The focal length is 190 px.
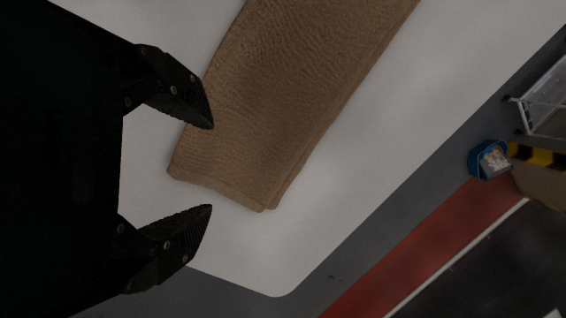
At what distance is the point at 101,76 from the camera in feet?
0.207

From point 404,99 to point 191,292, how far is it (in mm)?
1723

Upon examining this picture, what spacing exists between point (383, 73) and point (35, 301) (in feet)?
1.117

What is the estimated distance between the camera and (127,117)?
224 millimetres

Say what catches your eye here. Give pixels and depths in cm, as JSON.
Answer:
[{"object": "blue bin", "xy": [477, 158], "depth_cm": 144.0}, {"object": "rack", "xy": [533, 102], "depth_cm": 123.8}]

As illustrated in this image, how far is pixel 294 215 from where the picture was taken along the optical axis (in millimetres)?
331

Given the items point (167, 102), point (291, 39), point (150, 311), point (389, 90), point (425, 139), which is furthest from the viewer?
point (150, 311)

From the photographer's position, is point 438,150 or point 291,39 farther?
point 438,150

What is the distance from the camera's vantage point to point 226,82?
222 millimetres

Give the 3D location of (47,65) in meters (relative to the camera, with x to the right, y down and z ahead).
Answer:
(-0.061, -0.024, 0.050)

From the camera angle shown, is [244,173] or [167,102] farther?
[244,173]

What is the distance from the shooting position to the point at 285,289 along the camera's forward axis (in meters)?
0.395

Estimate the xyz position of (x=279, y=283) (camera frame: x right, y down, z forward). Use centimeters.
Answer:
(-0.8, 24.8, 38.5)

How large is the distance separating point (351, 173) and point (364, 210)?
9.1 cm

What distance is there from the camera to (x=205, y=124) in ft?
0.577

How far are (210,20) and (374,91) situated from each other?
228 millimetres

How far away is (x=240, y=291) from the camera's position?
148.9 cm

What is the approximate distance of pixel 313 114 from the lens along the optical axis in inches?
10.32
